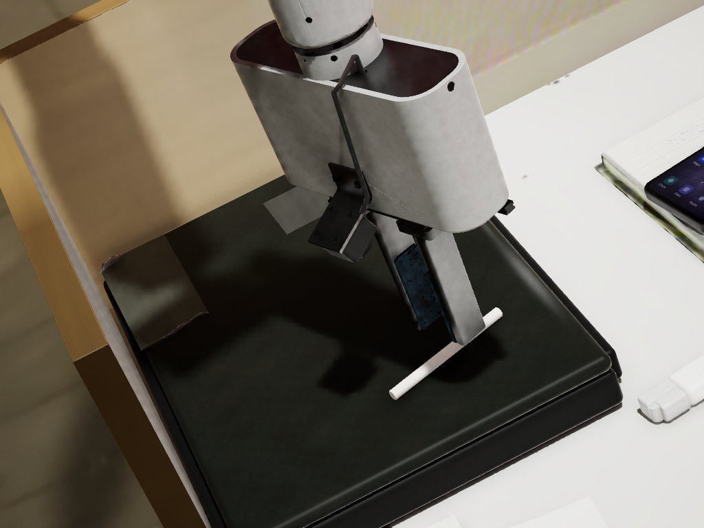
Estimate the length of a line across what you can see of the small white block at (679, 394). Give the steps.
Real span ≈ 2.2 cm
Opposite edges: (669, 378), (689, 408)
Span in the image = √((689 − 669)² + (408 − 378)²) = 36 px
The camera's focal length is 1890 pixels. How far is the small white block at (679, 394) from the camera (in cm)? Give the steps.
Distance from the camera = focal length × real span / span in the image = 1890 × 2.2 / 36 = 115.5 cm
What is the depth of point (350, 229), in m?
1.03
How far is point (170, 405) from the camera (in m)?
1.22
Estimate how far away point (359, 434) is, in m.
1.11
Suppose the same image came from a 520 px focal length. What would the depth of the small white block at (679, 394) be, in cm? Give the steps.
Distance from the camera = focal length × real span / span in the image = 520 × 2.2 / 36 = 31.8 cm
